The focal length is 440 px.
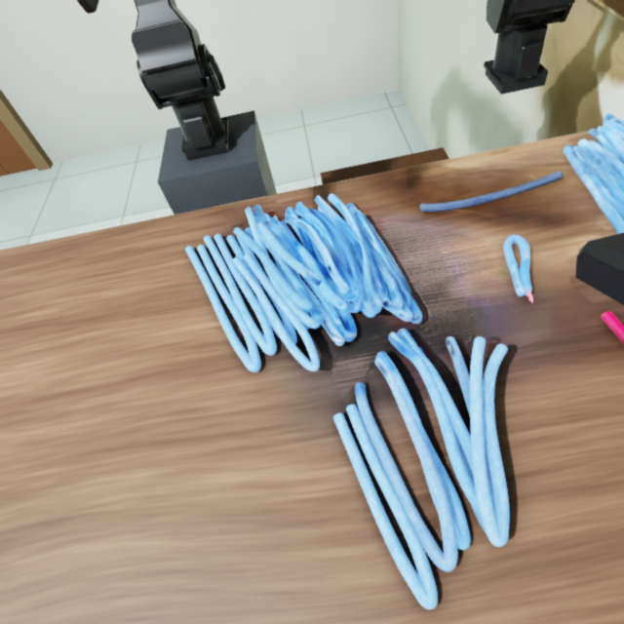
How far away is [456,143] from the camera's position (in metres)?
1.45

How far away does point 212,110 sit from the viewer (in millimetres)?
590

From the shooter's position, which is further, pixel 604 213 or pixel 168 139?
pixel 168 139

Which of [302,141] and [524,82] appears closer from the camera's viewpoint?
[524,82]

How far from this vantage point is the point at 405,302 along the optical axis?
39.6cm

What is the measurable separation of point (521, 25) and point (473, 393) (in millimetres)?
493

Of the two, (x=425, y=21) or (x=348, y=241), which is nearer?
(x=348, y=241)

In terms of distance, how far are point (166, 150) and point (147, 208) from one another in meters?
1.32

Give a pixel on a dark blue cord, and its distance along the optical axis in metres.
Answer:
[458,205], 0.468 metres

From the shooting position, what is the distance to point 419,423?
0.32 meters

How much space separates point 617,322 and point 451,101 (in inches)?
50.74

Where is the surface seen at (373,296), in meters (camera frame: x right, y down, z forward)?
(0.053, -0.013, 0.380)

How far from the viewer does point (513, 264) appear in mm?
406

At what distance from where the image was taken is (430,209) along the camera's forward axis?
47.0 cm

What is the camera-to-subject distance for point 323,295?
407mm

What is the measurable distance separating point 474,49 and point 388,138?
2.360 ft

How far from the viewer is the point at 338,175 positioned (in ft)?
3.48

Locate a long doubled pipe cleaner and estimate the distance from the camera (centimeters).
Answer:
[416,584], 26.8 centimeters

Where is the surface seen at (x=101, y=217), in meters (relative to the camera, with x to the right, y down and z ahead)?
(-0.890, -0.399, 1.872)
